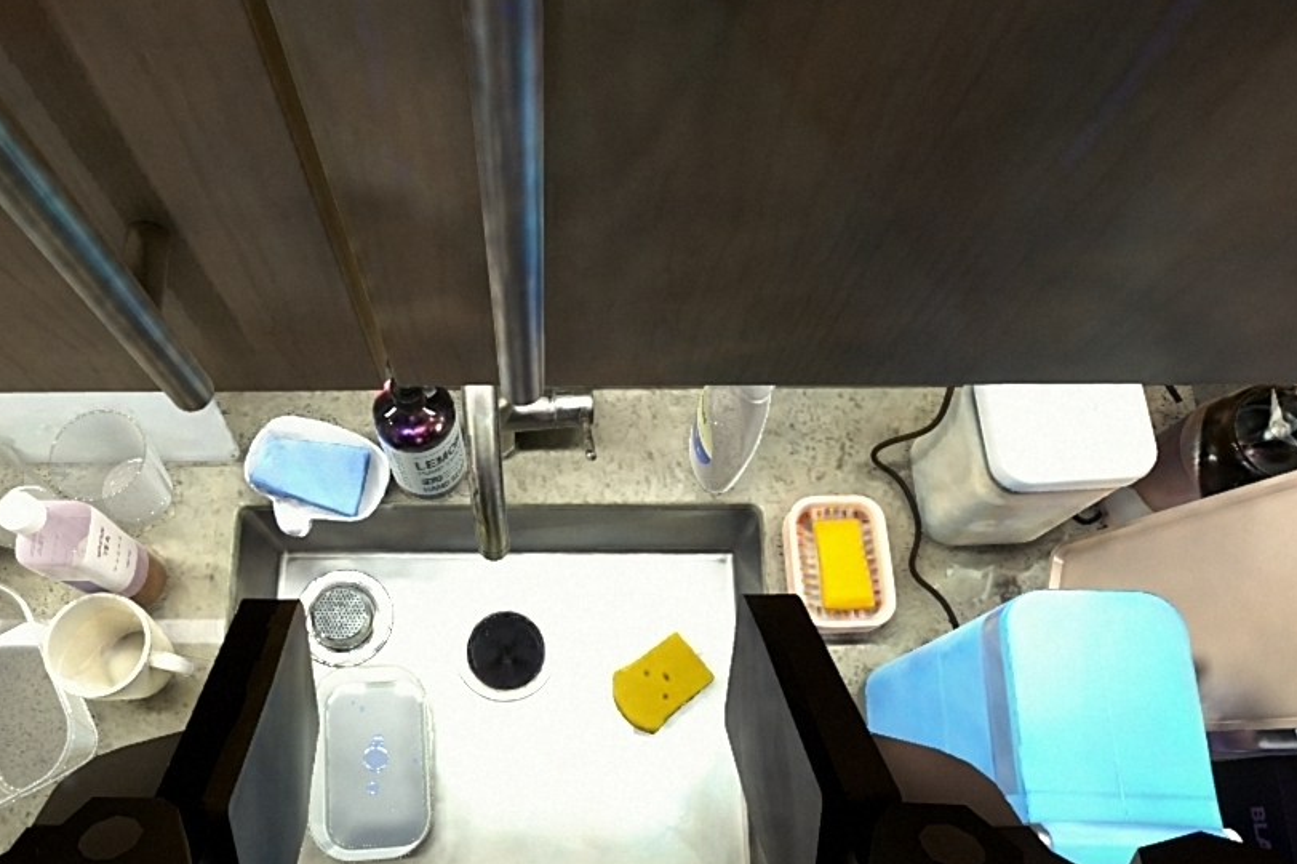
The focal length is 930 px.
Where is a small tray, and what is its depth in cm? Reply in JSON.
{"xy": [805, 584], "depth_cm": 86.5}
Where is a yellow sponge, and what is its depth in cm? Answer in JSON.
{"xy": [645, 688], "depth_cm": 100.4}
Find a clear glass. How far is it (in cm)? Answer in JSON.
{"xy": [115, 469], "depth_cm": 93.7}
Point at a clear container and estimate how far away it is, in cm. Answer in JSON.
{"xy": [5, 693], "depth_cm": 88.8}
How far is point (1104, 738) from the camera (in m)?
0.558
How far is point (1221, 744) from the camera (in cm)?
68.9
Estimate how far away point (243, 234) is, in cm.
23.2
